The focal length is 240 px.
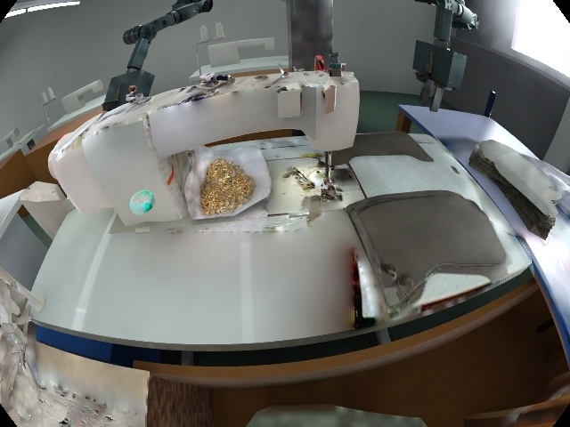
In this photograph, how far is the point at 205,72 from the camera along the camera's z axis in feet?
5.35

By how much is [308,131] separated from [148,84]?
0.38 meters

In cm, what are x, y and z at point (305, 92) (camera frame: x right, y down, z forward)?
(2.9, -17.0, 29.9)

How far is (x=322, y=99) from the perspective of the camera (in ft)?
0.98

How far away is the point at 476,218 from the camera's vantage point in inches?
14.86

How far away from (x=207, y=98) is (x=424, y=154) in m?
0.55

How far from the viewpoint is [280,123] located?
0.33m

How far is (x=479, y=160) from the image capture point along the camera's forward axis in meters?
0.48

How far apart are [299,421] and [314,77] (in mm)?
555

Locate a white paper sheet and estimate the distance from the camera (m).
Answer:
(251, 158), 0.522 m

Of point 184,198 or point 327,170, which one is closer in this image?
point 184,198

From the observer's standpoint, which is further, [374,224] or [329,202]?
[329,202]

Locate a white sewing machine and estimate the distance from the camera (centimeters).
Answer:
(139, 141), 29.8 centimeters

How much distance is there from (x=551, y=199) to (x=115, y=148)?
1.00m

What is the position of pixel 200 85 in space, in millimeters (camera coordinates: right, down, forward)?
(-130, -197, 311)

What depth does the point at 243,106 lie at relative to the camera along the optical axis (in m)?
0.30

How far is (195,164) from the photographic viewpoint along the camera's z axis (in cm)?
45.3

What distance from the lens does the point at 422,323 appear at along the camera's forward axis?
92.3 cm

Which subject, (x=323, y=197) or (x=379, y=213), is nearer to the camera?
(x=379, y=213)

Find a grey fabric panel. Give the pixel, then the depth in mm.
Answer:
(362, 148), 564 mm
